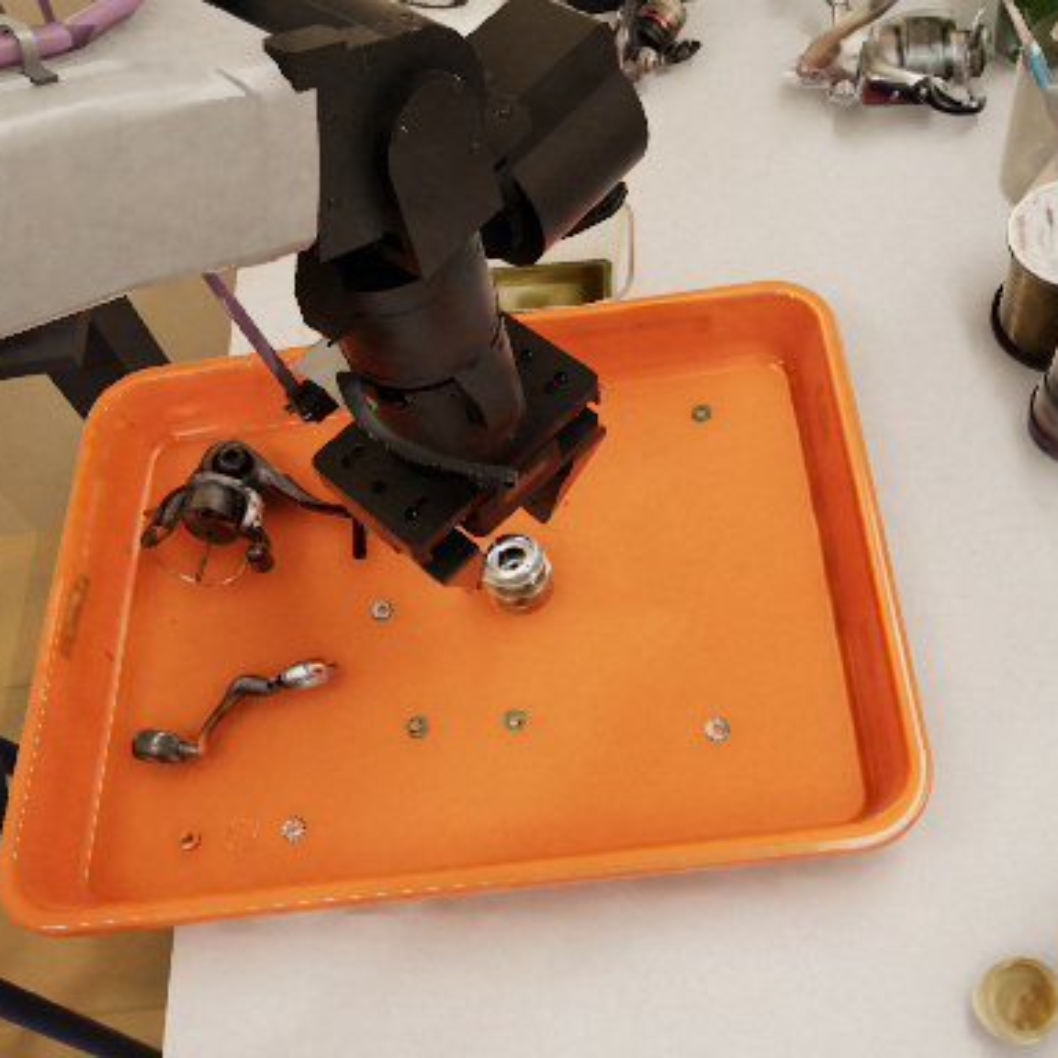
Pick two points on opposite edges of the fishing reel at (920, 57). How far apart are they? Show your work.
Actual size ≈ 11.5 cm
Endpoints: (799, 57), (991, 57)
Size in the image = 991 − 799 = 192 px
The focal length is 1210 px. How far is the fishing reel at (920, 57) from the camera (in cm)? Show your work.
Distance = focal length × actual size / size in the image = 1210 × 11.5 / 192 = 72.5 cm
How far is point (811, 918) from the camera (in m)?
0.511
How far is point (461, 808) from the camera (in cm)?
55.7
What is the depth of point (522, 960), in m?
0.520
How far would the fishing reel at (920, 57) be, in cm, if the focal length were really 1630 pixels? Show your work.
Distance = focal length × actual size / size in the image = 1630 × 11.5 / 192 = 97.6 cm
